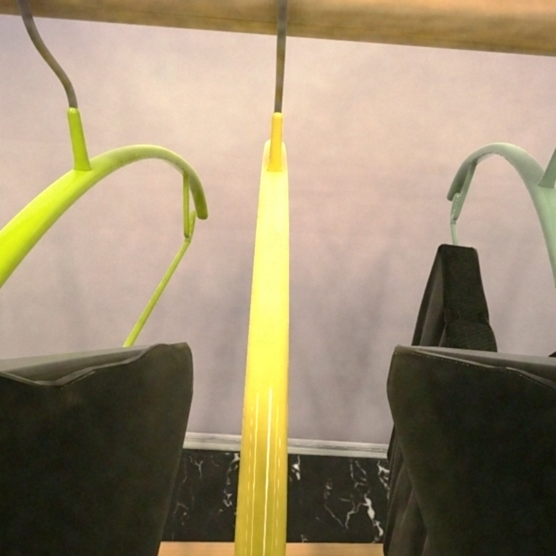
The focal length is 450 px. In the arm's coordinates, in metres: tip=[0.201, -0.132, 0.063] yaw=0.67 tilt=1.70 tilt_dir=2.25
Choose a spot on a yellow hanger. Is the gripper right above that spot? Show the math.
Yellow hanger: pixel (265, 419)
Going straight down, the gripper lands at: (278, 478)
Error right in the picture ~ -0.003 m
Error up in the picture ~ 0.012 m
Picture right, in the arm's axes = (cos(yaw), sin(yaw)) = (cos(0.67), sin(0.67)) = (0.784, 0.621)
Picture up, in the arm's axes = (-sin(yaw), cos(yaw)) = (-0.621, 0.784)
Move = error right * picture right + error up * picture up = -0.003 * (0.784, 0.621) + 0.012 * (-0.621, 0.784) = (-0.010, 0.008) m
Target = tip + move = (0.201, -0.132) + (-0.010, 0.008) = (0.191, -0.124) m
Distance to move = sqrt((-0.010)**2 + 0.008**2) = 0.013 m
Lined up (within 0.02 m)? 0.013 < 0.02, so yes
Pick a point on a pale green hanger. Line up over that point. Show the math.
Pale green hanger: pixel (462, 180)
Going straight down, the gripper lands at: (278, 478)
Error right in the picture ~ 0.166 m
Error up in the picture ~ 0.328 m
Picture right, in the arm's axes = (cos(yaw), sin(yaw)) = (cos(0.67), sin(0.67)) = (0.784, 0.621)
Picture up, in the arm's axes = (-sin(yaw), cos(yaw)) = (-0.621, 0.784)
Move = error right * picture right + error up * picture up = 0.166 * (0.784, 0.621) + 0.328 * (-0.621, 0.784) = (-0.074, 0.360) m
Target = tip + move = (0.201, -0.132) + (-0.074, 0.360) = (0.127, 0.228) m
Distance to move = sqrt((-0.074)**2 + 0.360**2) = 0.368 m
Lined up to begin with (within 0.02 m)? 0.368 >= 0.02, so no
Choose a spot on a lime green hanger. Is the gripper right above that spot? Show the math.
Lime green hanger: pixel (17, 250)
Going straight down, the gripper lands at: (278, 478)
Error right in the picture ~ -0.081 m
Error up in the picture ~ 0.055 m
Picture right, in the arm's axes = (cos(yaw), sin(yaw)) = (cos(0.67), sin(0.67)) = (0.784, 0.621)
Picture up, in the arm's axes = (-sin(yaw), cos(yaw)) = (-0.621, 0.784)
Move = error right * picture right + error up * picture up = -0.081 * (0.784, 0.621) + 0.055 * (-0.621, 0.784) = (-0.098, -0.007) m
Target = tip + move = (0.201, -0.132) + (-0.098, -0.007) = (0.103, -0.139) m
Distance to move = sqrt((-0.098)**2 + (-0.007)**2) = 0.098 m
Lined up (within 0.02 m)? 0.098 >= 0.02, so no
